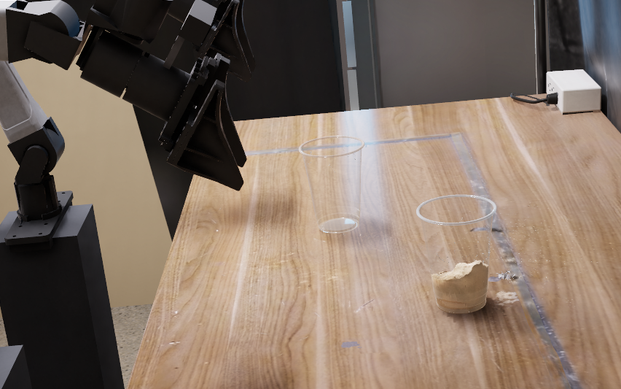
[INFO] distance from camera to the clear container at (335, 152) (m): 1.68
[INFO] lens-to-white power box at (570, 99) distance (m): 2.07
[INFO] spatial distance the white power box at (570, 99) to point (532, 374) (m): 0.95
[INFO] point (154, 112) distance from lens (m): 1.21
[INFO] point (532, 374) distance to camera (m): 1.22
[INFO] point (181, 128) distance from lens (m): 1.22
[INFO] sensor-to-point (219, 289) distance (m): 1.50
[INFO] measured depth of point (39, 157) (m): 1.73
